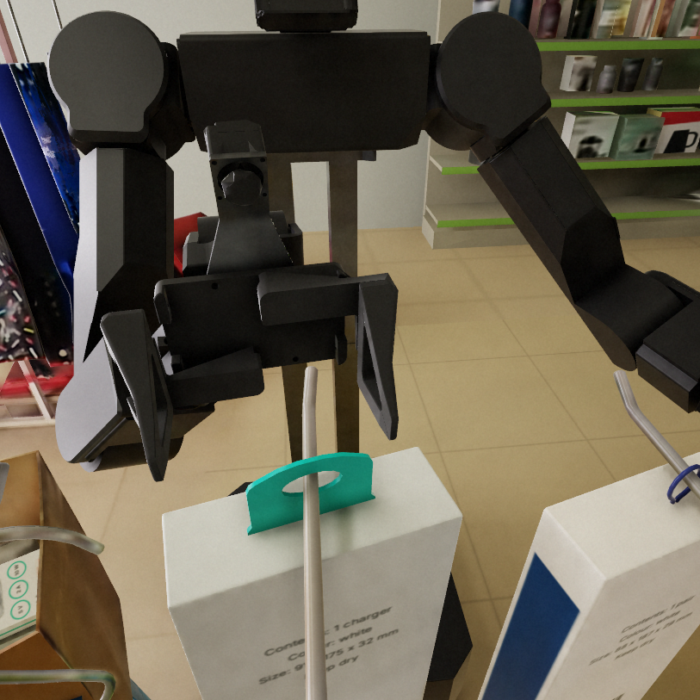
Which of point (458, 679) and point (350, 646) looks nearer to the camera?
point (350, 646)

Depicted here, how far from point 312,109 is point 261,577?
529mm

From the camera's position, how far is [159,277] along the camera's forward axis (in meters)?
0.553

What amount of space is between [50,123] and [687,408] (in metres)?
1.631

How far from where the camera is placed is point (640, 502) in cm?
17.3

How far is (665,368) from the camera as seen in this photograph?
1.932ft

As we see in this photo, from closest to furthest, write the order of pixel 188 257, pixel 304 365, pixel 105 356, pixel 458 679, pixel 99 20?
pixel 188 257 < pixel 105 356 < pixel 99 20 < pixel 304 365 < pixel 458 679

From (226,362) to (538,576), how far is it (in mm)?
188

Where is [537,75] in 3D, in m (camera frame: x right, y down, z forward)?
(0.206, -0.302, 0.558)

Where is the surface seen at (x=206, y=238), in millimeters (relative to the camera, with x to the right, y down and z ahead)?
(-92, -71, 323)

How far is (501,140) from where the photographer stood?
0.566 m

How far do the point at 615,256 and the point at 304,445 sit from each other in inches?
24.98

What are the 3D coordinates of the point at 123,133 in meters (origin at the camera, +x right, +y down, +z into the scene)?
(-0.230, -0.220, 0.516)

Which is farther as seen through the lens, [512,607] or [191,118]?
[191,118]

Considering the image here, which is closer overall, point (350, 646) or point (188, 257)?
point (350, 646)

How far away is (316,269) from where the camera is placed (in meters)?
0.275

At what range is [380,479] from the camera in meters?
0.171

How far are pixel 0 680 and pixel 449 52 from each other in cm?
61.5

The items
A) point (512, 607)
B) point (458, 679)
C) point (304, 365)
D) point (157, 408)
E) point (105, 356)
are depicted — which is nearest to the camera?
point (512, 607)

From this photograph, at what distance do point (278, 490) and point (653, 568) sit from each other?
0.122 metres

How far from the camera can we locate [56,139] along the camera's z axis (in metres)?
1.430

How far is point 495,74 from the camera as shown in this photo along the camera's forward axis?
1.816 feet

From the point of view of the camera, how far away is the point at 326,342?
30.8 cm
